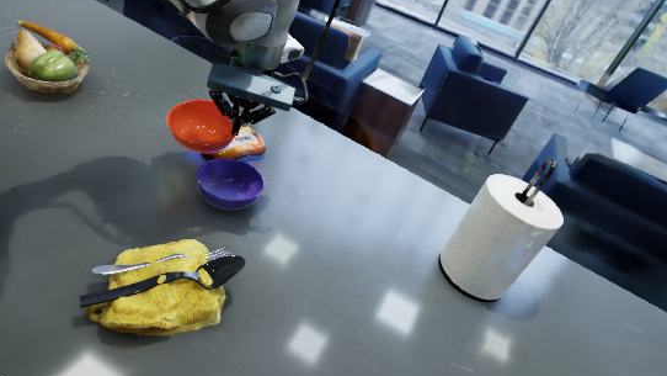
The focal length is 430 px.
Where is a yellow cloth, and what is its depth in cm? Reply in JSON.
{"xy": [144, 311], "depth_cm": 58.7}
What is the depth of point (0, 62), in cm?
103.3
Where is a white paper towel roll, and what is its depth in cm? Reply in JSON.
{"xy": [503, 248], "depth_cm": 80.8}
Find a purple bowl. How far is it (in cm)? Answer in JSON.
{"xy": [234, 194], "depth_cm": 91.2}
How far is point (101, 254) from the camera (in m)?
0.694
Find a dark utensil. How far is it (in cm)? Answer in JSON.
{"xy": [234, 263], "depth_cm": 68.1}
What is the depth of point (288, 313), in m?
0.717
